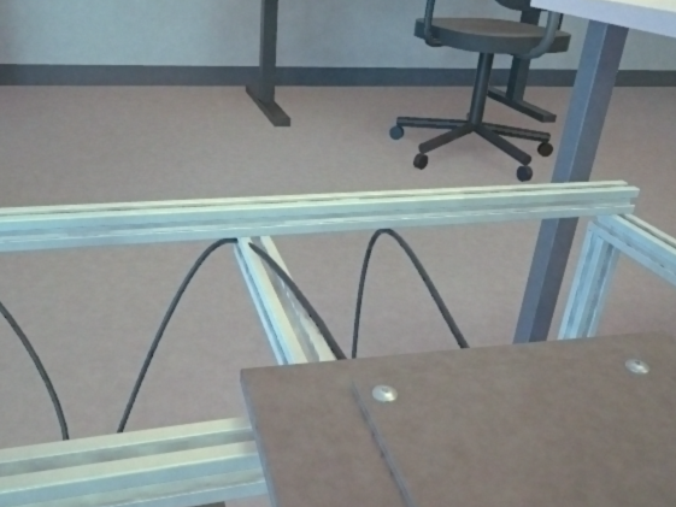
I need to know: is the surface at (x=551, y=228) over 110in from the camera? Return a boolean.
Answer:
false
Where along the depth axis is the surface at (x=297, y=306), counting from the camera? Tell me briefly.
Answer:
About 13.7in from the camera.
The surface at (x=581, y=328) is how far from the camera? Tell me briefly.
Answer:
21.6in.
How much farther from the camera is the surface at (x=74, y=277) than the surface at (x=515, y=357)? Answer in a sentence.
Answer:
Depth difference is 48.7in.
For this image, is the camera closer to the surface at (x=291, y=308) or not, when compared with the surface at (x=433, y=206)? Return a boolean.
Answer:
true
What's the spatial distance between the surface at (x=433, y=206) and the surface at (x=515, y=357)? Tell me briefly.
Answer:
Roughly 7.7in.
